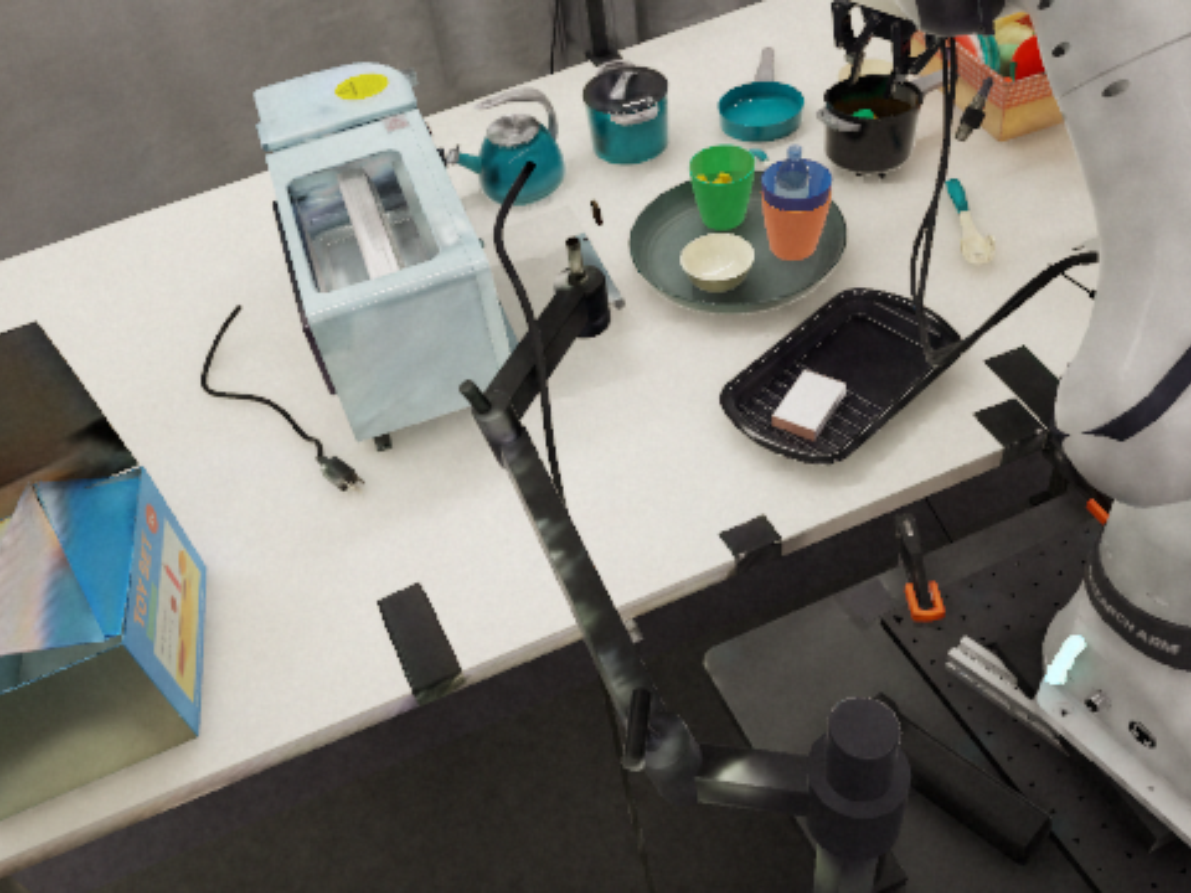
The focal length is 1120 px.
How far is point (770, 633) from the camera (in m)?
1.031
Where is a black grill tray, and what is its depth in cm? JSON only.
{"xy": [887, 380], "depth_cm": 115.6}
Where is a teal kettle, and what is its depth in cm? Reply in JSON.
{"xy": [542, 182], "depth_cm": 144.0}
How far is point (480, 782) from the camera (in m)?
1.774
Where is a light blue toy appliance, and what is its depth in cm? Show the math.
Location: (343, 147)
Edge pixels: (290, 282), (466, 212)
Apparent size = sqrt((466 - 290)**2 + (282 - 212)**2) = 189 px
Physical size ~ 19.1 cm
Distance = focal length * physical size / apparent size = 1120 * 19.1 / 189 = 113.2 cm
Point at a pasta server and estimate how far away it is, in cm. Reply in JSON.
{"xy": [988, 249], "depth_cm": 125.5}
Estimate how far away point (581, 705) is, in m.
1.836
